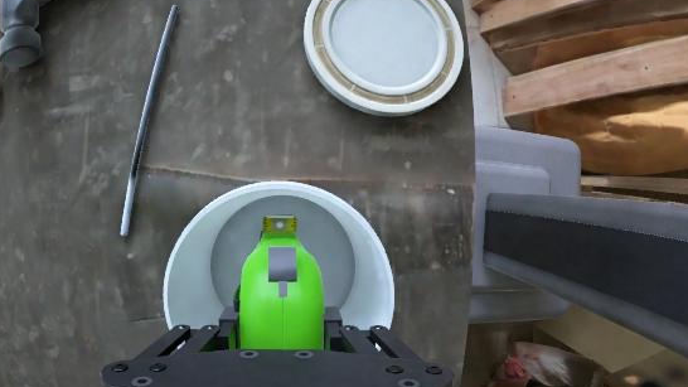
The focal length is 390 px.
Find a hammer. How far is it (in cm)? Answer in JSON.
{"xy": [27, 47], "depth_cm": 21.5}
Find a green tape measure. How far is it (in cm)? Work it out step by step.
Location: (267, 296)
Edges: (240, 281), (322, 282)
Apparent size = sqrt((322 - 240)**2 + (282 - 281)**2) = 82 px
True size ~ 3.2 cm
Distance = focal length * true size / apparent size = 390 * 3.2 / 82 = 15.2 cm
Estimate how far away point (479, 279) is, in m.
0.833
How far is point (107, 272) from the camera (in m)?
0.268
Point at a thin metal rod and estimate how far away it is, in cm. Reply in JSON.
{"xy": [137, 161], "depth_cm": 25.2}
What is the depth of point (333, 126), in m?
0.252
